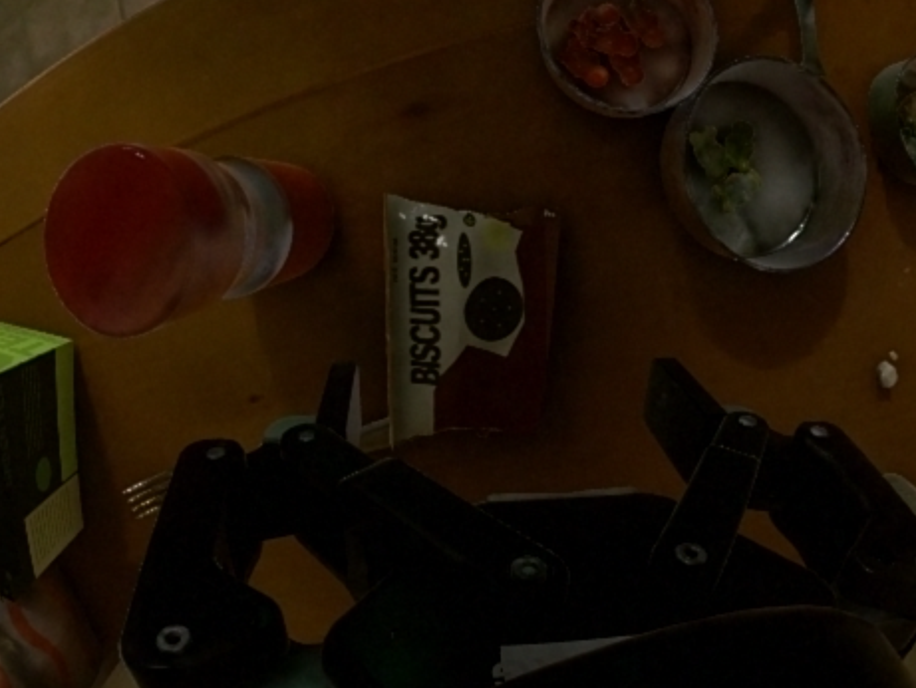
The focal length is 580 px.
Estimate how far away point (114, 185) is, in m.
0.131
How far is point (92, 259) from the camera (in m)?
0.137
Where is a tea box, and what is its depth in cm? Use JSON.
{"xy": [6, 504], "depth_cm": 22.5}
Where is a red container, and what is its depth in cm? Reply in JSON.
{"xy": [299, 241], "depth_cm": 20.9}
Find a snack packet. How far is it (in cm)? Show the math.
Location: (477, 297)
Endpoints: (471, 213), (471, 429)
Apparent size = 429 - 213 = 216 px
True size: about 8.6 cm
Depth = focal length * true size / apparent size = 580 * 8.6 / 216 = 23.1 cm
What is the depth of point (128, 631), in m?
0.068
